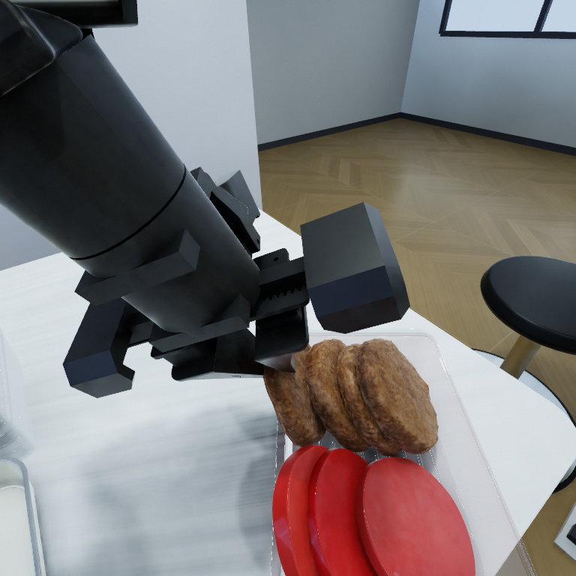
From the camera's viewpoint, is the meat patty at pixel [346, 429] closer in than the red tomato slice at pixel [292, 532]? No.
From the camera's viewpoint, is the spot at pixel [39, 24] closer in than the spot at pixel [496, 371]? Yes.
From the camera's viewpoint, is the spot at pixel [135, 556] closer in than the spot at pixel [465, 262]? Yes.
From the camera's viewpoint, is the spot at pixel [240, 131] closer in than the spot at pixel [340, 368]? No.
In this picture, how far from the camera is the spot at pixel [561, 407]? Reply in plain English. In camera coordinates, the spot at pixel [561, 407] has a depth of 1166 mm.
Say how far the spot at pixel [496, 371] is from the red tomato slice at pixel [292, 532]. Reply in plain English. Straight-line distance, the spot at pixel [496, 371] to the red tomato slice at pixel [292, 532]: 260 mm.
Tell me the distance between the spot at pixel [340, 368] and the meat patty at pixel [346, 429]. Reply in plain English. The distance of the spot at pixel [340, 368] from the meat patty at pixel [346, 429] is about 45 mm.
